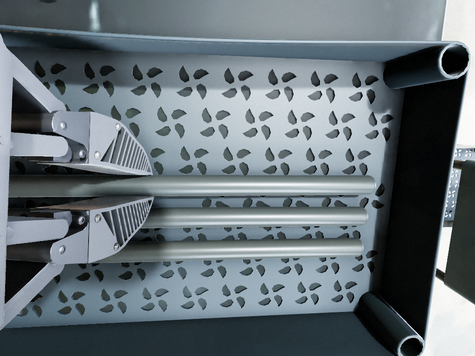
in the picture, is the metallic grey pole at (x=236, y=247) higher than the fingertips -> No.
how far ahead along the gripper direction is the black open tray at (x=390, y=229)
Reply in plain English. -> The black open tray at (x=390, y=229) is 59 millimetres ahead.
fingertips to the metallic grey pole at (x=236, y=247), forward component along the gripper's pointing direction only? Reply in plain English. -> Around 22 millimetres forward.
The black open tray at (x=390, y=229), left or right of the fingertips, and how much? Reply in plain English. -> Close to 171 millimetres right.
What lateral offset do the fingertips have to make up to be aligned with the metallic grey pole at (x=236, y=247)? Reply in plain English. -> It comes to 63 millimetres right.
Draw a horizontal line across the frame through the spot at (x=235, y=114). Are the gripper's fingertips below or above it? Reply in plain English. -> The gripper's fingertips appear below the spot at (x=235, y=114) in the frame.
